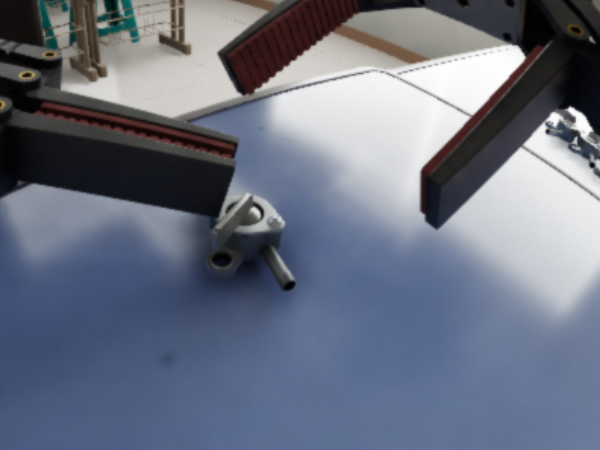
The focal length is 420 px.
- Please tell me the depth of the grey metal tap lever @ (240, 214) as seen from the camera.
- 13.9 centimetres, roughly.
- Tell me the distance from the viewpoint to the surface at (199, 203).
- Estimated at 13.8 centimetres.
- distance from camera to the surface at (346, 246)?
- The depth is 16.6 centimetres.
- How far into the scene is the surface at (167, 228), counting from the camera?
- I'd estimate 15.9 centimetres.
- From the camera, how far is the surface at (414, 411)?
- 11.6 centimetres from the camera.
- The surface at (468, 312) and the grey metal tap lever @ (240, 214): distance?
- Around 9.2 centimetres, point to point.
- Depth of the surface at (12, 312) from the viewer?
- 11.7 centimetres.
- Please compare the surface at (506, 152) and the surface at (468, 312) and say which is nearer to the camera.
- The nearer one is the surface at (506, 152).
